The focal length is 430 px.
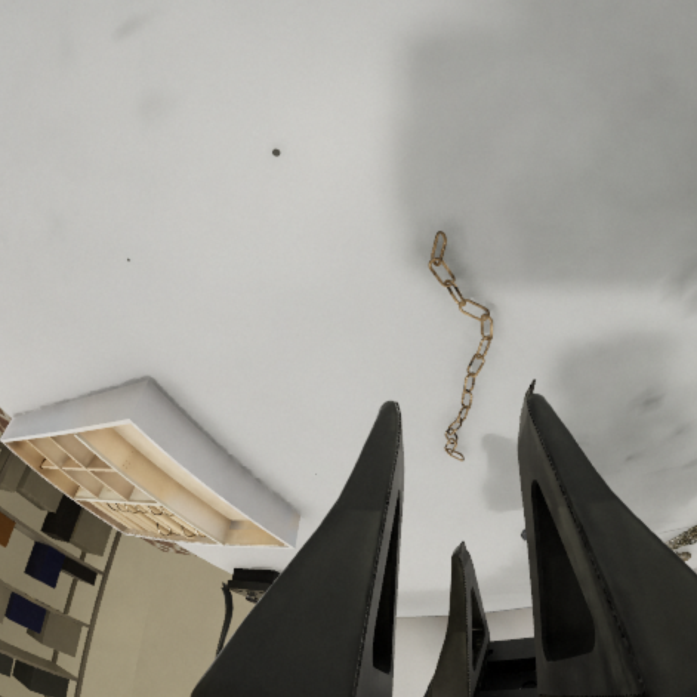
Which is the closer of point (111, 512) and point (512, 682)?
point (512, 682)

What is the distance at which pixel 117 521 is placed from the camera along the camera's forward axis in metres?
0.367

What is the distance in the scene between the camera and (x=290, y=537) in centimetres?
28.4

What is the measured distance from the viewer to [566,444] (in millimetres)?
73

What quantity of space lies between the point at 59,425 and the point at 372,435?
239 mm

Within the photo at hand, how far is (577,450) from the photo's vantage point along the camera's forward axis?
71mm

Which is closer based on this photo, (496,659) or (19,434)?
(496,659)

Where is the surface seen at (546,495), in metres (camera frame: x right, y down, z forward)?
(0.036, 0.028, 0.072)

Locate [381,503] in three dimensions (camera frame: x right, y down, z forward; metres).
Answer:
(0.005, 0.026, 0.068)

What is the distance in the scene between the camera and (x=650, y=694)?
0.029m

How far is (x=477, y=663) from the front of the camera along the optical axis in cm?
15.5

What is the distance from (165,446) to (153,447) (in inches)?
2.24

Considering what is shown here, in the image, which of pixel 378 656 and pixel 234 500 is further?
pixel 234 500

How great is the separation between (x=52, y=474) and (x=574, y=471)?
1.336 ft

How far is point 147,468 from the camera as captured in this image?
0.266 m

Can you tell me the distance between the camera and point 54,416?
24.5 cm
